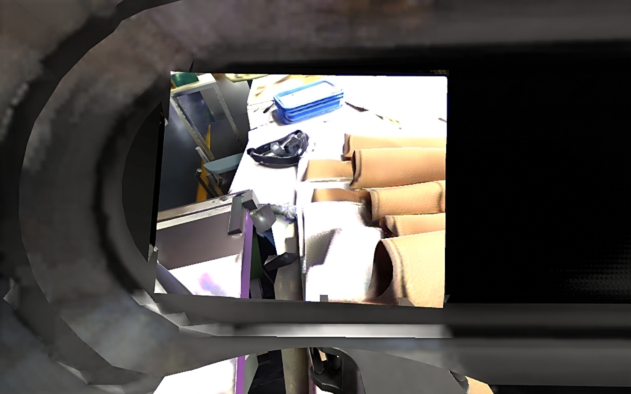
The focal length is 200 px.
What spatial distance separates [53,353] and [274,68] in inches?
0.98

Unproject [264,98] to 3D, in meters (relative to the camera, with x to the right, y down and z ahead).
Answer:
(-0.277, -0.535, 1.078)

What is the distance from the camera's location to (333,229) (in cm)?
37.1

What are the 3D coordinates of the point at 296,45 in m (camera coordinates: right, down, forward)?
(-0.002, -0.014, 0.018)

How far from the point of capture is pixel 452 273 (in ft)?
0.050

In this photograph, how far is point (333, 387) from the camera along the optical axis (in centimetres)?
10.6

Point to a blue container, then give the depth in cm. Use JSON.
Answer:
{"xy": [303, 112], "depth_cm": 82.9}

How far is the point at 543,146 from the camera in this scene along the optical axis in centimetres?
1.5

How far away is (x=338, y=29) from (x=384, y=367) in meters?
0.127

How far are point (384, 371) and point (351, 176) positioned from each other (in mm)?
441

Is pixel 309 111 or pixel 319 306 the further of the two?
pixel 309 111

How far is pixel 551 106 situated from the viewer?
1.5cm

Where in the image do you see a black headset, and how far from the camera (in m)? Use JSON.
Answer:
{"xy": [294, 152], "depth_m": 0.574}

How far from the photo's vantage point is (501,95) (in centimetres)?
1.5

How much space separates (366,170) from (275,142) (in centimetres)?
34.4

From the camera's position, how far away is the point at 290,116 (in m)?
0.826

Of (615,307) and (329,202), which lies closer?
(615,307)

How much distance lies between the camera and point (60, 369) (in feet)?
0.036

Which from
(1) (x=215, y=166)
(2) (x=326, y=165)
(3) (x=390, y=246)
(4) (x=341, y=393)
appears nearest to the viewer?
(4) (x=341, y=393)
